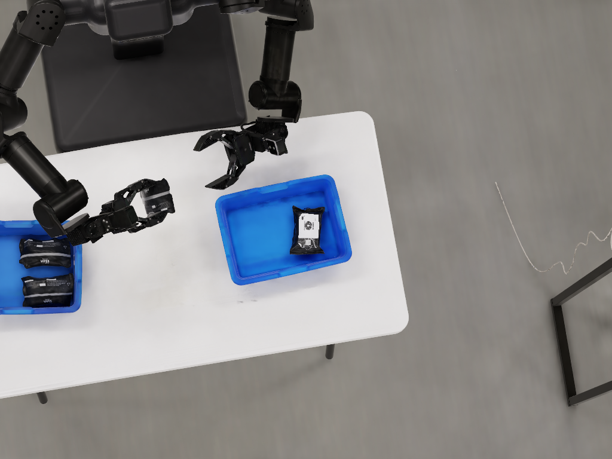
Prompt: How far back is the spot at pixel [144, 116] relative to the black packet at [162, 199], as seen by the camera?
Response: 0.83m

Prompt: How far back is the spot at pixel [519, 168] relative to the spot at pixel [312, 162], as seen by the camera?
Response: 0.81m

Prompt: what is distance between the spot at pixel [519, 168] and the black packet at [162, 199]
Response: 1.52m

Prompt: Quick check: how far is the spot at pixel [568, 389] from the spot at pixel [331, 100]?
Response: 1.14m

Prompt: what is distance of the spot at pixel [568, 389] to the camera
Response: 5.42m

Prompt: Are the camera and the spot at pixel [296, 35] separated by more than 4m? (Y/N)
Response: Y

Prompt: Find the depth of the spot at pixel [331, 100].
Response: 5.56m

